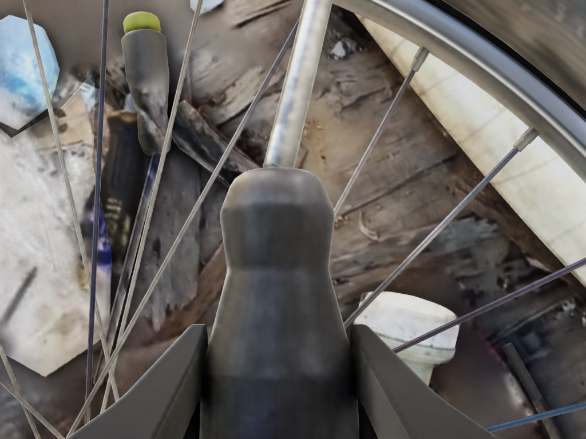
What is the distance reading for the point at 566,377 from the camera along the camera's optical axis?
38.3cm

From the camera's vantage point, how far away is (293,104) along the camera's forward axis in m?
0.12

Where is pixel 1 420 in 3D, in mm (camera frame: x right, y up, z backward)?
(-180, -124, -365)

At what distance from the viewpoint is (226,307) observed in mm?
103

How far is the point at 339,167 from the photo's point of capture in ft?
1.32

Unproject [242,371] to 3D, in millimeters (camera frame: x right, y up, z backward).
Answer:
(-8, -25, -96)

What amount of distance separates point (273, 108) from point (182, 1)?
10.1cm

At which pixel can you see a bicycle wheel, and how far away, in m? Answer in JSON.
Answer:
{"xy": [522, 38], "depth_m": 0.186}

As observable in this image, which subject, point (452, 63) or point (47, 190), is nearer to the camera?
point (452, 63)

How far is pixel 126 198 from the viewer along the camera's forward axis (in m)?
0.39

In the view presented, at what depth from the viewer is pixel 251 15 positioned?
417 mm

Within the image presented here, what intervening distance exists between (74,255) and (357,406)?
1.031 feet

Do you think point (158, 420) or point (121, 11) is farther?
point (121, 11)

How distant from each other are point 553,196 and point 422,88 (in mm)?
102

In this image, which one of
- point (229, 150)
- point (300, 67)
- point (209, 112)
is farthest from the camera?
point (209, 112)

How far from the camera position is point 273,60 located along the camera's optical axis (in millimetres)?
412

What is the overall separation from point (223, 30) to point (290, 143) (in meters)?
0.33

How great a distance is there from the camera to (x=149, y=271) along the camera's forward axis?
15.12 inches
